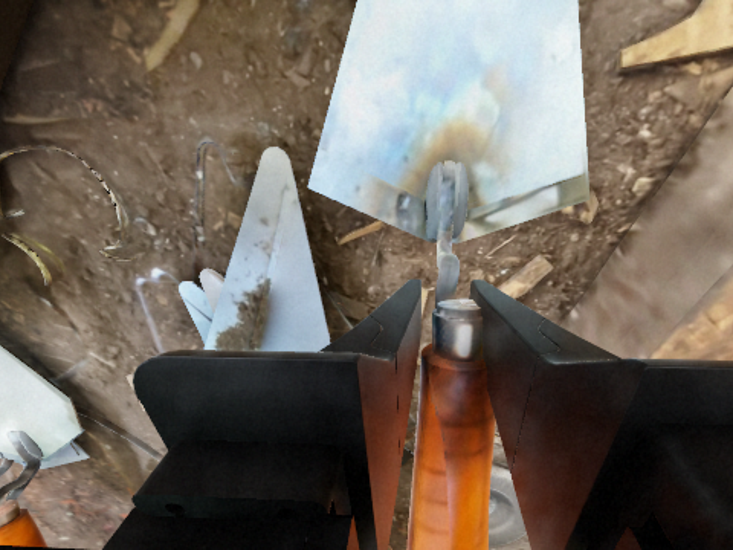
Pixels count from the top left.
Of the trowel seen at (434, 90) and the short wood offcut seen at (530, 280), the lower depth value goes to the trowel.
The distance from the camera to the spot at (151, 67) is 19 centimetres.
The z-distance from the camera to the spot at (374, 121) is 14 centimetres.
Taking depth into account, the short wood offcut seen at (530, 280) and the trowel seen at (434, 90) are 13 centimetres apart.
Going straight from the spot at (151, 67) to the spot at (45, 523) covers 54 centimetres.
